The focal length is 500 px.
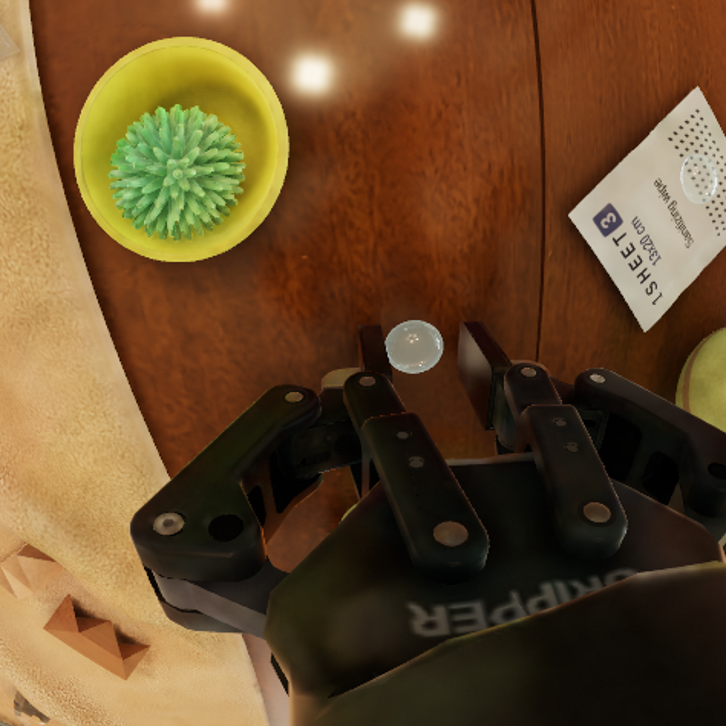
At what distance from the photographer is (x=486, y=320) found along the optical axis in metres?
0.178

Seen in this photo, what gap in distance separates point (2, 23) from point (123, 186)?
0.090m

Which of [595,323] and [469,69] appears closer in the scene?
[469,69]

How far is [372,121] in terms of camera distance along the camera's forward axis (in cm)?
14.4

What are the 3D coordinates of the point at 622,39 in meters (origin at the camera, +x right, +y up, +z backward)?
(0.094, 0.112, -0.134)

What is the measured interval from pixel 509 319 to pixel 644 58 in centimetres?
11.2

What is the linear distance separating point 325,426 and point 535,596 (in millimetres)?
66

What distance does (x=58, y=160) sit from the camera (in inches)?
5.45

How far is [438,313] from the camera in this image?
0.175m

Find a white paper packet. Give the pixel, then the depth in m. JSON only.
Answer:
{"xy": [648, 244], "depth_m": 0.163}

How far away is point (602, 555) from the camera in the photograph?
7.1cm

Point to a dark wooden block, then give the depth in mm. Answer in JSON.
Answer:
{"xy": [124, 657], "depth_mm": 231}

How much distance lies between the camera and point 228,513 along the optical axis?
83 millimetres

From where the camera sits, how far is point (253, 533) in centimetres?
7.9

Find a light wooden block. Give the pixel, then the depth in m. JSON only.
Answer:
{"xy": [31, 567], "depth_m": 0.187}

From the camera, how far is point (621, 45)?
0.135 metres

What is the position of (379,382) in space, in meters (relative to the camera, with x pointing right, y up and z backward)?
(0.004, -0.005, -0.124)

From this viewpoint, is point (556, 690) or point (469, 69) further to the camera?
point (469, 69)

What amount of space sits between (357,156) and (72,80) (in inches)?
4.00

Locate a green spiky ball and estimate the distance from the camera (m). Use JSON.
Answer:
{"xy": [172, 190], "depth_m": 0.114}
